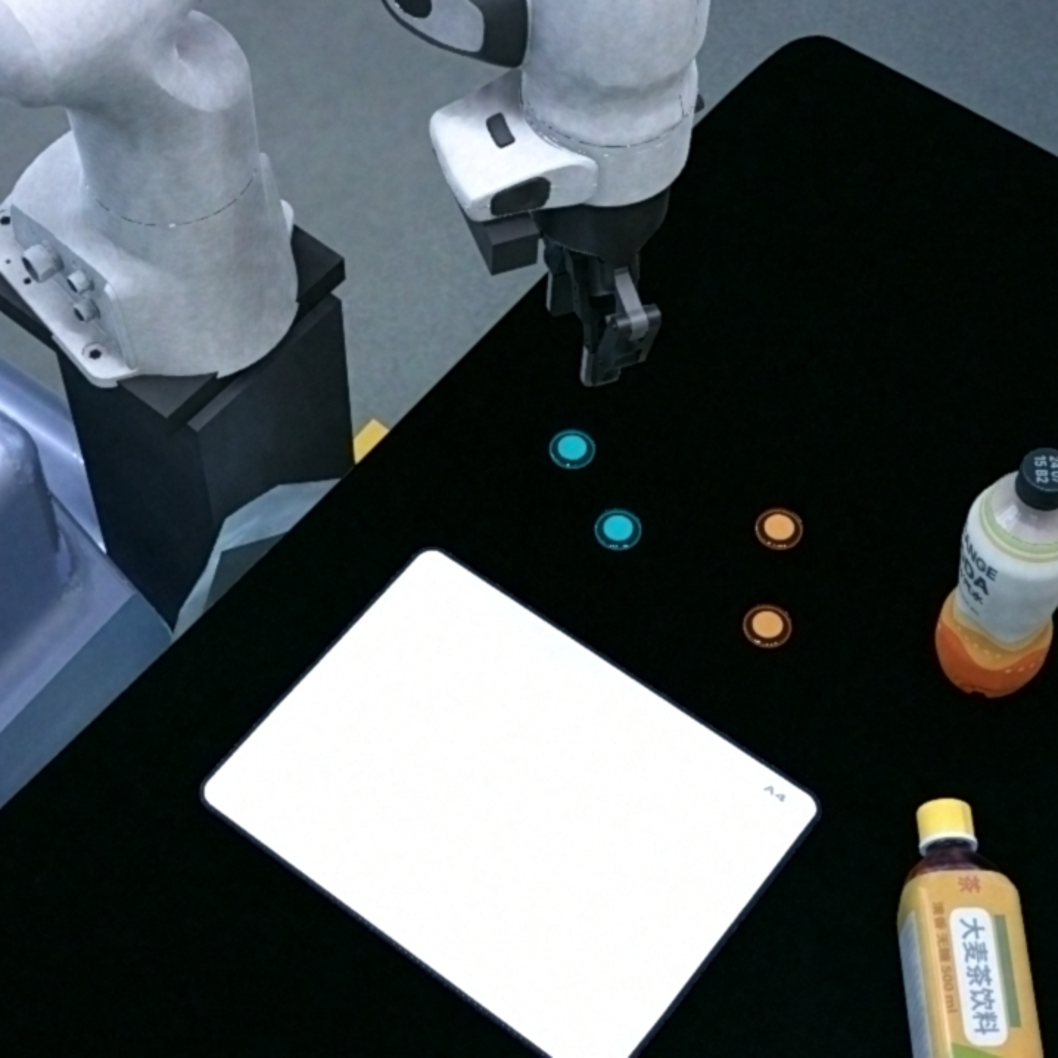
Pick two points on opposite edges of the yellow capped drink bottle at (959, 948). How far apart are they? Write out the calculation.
True span ~ 7.1 cm
Endpoints: (900, 956), (1025, 941)
Span in the image = sqrt((1025 - 900)**2 + (956 - 941)**2) = 126 px
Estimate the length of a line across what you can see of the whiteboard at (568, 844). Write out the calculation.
True span ~ 29.8 cm
Endpoints: (317, 657), (716, 954)
Span in the image = sqrt((716 - 317)**2 + (954 - 657)**2) = 497 px
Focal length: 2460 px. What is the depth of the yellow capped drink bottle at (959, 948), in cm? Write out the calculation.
Depth = focal length * true span / span in the image = 2460 * 7.1 / 126 = 138.6 cm
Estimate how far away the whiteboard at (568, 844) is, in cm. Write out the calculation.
Depth = focal length * true span / span in the image = 2460 * 29.8 / 497 = 147.5 cm
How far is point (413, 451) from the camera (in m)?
1.58
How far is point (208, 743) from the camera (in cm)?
147.5
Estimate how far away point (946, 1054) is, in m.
1.29
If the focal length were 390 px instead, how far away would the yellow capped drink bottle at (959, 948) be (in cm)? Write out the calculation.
Depth = focal length * true span / span in the image = 390 * 7.1 / 126 = 22.0 cm
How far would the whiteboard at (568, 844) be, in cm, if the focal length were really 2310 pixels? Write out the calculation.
Depth = focal length * true span / span in the image = 2310 * 29.8 / 497 = 138.5 cm
